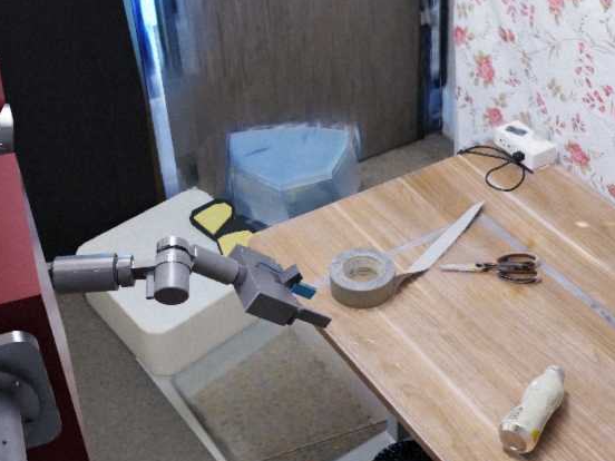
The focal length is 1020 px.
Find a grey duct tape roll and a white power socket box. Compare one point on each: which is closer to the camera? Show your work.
Grey duct tape roll: pixel (362, 300), depth ≈ 195.5 cm
White power socket box: pixel (534, 146), depth ≈ 234.8 cm
Compare the depths: 195.5 < 234.8
Closer: grey duct tape roll
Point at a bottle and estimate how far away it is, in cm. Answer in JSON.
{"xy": [516, 430], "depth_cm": 165.2}
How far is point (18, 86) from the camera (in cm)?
288.9
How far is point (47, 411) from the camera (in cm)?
100.7
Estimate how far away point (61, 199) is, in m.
3.163
